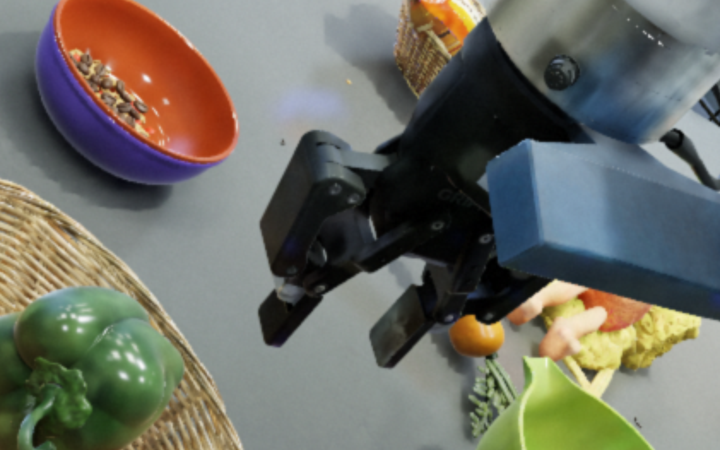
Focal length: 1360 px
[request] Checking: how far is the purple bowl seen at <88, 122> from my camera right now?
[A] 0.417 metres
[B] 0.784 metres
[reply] B
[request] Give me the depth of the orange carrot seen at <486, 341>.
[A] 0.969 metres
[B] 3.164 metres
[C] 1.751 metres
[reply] A
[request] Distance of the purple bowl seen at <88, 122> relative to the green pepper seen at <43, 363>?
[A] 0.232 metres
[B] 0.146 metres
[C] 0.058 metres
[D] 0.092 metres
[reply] A
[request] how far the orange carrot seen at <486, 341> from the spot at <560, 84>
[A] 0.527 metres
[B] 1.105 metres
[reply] A
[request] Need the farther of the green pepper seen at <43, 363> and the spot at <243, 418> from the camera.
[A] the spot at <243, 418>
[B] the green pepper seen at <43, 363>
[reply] A
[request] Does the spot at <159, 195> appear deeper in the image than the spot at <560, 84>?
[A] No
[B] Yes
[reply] B
